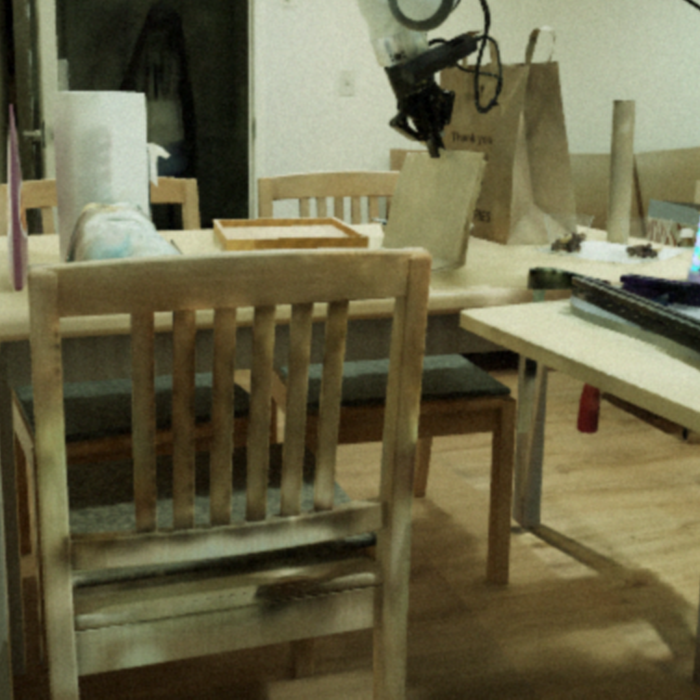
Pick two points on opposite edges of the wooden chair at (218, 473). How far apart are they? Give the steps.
True size ≈ 46.6 cm
Edge pixels: (37, 473), (414, 473)
Size in pixels = 414 - 37 = 377 px
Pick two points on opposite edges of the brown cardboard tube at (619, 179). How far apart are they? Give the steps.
True size ≈ 27.7 cm
Edge pixels: (616, 242), (624, 100)
Size in pixels = sqrt((624 - 616)^2 + (242 - 100)^2) = 142 px
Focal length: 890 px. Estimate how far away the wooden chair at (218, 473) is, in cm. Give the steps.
Distance from the camera = focal length * true size / size in pixels = 890 * 46.6 / 377 = 110.0 cm
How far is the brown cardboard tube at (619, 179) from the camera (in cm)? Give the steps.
Distance from the camera = focal length * true size / size in pixels = 890 * 27.7 / 142 = 173.6 cm
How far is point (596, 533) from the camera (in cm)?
220.7
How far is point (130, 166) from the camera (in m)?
1.393
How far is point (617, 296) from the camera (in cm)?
105.7
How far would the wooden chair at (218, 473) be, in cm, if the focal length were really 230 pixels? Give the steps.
Distance from the camera = focal length * true size / size in pixels = 230 * 46.6 / 377 = 28.4 cm
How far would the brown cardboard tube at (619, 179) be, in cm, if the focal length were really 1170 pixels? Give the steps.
Distance from the camera = focal length * true size / size in pixels = 1170 * 27.7 / 142 = 228.2 cm
